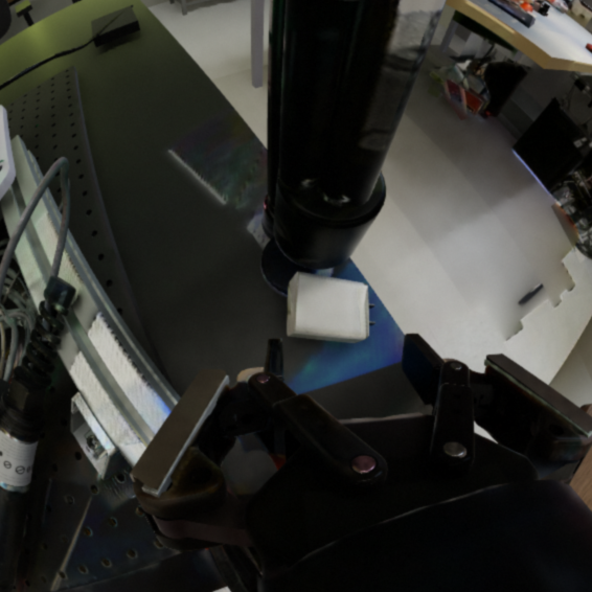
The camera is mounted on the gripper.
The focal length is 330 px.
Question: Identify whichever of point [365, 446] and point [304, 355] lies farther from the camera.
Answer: Point [304, 355]

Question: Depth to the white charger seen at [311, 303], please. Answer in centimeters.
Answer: Roughly 19.2 centimetres

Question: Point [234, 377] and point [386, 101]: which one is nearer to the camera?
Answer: Point [386, 101]

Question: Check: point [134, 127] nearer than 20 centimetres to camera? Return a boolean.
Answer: False

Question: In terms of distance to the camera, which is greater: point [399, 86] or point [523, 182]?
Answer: Point [523, 182]

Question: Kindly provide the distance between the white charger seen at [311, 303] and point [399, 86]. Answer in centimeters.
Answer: Roughly 13.0 centimetres

